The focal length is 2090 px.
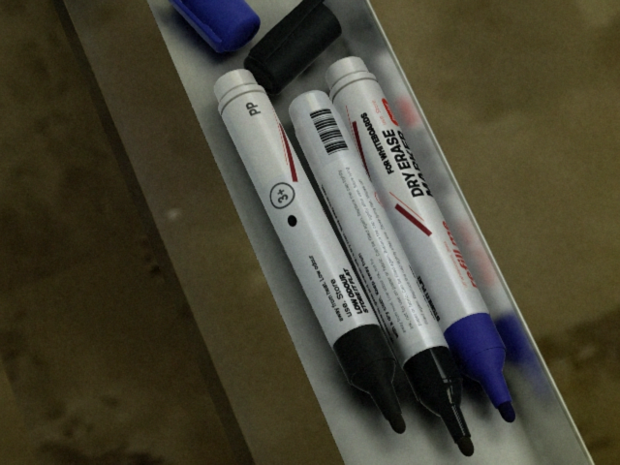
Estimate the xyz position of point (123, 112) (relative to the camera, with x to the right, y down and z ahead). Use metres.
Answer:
(-0.145, -0.093, 1.623)

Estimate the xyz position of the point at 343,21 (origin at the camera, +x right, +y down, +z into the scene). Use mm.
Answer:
(11, -68, 675)

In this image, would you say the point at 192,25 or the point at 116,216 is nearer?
the point at 192,25

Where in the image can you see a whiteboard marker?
(456,321)

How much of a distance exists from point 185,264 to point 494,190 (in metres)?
0.237

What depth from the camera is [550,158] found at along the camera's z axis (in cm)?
157.2

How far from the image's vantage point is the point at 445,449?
1.998ft

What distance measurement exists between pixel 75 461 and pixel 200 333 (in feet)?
0.427

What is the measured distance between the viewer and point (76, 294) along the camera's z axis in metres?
1.558

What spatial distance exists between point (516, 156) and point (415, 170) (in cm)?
94.7

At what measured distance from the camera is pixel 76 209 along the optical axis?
5.216ft

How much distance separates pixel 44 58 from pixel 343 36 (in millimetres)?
1003

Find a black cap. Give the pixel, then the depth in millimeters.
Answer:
(309, 31), 659 millimeters

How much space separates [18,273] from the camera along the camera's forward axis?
157.1 centimetres

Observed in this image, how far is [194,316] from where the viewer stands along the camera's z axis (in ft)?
4.960

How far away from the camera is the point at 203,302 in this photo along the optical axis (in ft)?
5.071

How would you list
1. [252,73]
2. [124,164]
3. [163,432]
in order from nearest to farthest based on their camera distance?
[252,73] → [163,432] → [124,164]

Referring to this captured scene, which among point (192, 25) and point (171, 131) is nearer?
point (192, 25)

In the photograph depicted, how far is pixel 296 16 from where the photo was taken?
659mm
